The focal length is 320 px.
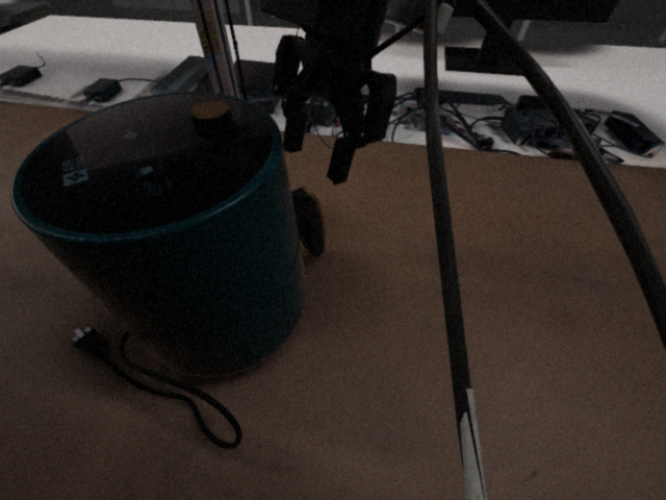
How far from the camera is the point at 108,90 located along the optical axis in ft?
2.835

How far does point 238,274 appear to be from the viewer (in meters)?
0.260

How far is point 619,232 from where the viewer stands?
7.5 centimetres

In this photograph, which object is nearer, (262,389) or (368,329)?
(262,389)

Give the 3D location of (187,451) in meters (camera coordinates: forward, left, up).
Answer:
(0.341, 0.160, -0.221)

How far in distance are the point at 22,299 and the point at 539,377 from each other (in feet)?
2.385

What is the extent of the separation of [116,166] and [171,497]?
0.325 m

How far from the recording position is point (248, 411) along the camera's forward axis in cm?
36.7

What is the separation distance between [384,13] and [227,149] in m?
0.179

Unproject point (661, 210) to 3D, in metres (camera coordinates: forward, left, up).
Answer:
(0.592, -0.589, 0.070)

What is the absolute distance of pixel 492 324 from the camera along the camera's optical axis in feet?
1.456

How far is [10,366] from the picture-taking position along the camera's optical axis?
0.394 meters

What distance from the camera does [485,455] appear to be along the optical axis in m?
0.346

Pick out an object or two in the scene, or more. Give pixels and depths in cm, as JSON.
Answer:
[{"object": "teal air fryer", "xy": [129, 197], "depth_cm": 21.9}, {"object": "adapter", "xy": [102, 88], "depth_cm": 85.7}]

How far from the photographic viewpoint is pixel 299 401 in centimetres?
37.6

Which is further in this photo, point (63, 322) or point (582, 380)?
point (63, 322)

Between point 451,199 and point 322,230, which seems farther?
point 451,199

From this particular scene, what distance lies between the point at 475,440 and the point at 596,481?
0.379m
